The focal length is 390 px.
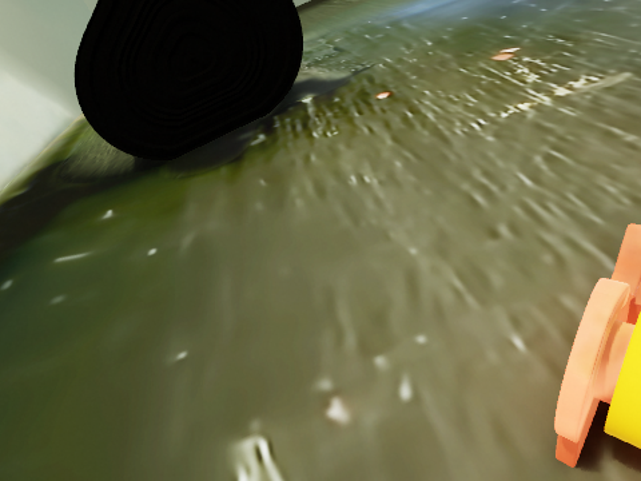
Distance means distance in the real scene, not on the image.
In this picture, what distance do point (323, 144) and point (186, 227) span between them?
0.148m

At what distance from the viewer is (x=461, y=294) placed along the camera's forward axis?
192 mm

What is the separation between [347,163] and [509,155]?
12.2cm

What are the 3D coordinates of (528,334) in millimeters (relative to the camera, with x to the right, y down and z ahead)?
(86, 39, 165)

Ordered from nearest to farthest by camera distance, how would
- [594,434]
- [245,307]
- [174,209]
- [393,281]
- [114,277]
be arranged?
[594,434]
[393,281]
[245,307]
[114,277]
[174,209]

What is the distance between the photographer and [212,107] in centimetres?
47.2

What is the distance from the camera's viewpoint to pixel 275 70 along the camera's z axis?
47.2 centimetres

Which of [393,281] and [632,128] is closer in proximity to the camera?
[393,281]

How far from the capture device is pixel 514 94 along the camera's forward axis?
1.067ft

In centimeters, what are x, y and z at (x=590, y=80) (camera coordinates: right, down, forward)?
(20.5, -12.1, 30.2)

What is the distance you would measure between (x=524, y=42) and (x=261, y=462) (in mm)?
442

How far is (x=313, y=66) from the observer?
1.969 ft

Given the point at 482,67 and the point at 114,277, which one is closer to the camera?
the point at 114,277

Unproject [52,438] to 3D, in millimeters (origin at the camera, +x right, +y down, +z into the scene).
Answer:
(-143, 106, 206)

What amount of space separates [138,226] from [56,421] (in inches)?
7.72

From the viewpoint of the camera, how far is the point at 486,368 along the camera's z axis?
0.160 meters

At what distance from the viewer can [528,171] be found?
245 millimetres

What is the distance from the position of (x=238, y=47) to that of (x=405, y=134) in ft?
0.785

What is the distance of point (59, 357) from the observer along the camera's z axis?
0.257 metres

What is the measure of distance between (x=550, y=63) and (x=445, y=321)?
0.289 meters

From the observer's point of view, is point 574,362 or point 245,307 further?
point 245,307

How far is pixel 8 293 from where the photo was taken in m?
0.354

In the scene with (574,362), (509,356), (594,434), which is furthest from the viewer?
(509,356)
